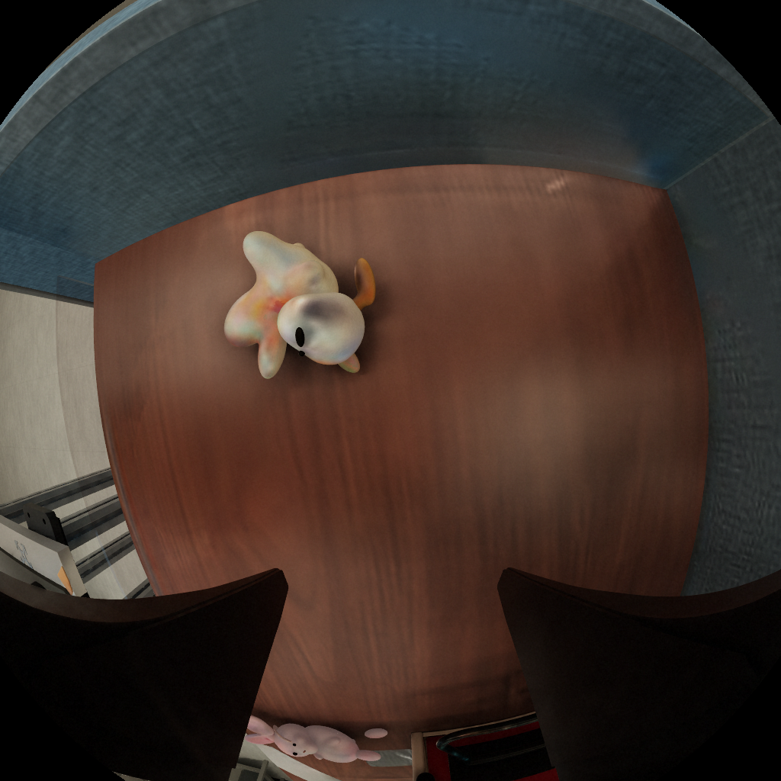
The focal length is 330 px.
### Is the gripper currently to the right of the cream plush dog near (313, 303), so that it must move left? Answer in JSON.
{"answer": true}

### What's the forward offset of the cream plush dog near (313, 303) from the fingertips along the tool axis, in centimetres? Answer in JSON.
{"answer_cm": 5.3}

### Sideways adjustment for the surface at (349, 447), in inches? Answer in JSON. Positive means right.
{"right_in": -0.8}

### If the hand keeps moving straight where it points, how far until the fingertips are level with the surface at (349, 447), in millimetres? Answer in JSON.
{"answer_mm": 62}

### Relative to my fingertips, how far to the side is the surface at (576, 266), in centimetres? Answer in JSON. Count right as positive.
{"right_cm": 9.6}

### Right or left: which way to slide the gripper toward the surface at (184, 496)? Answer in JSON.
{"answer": "left"}

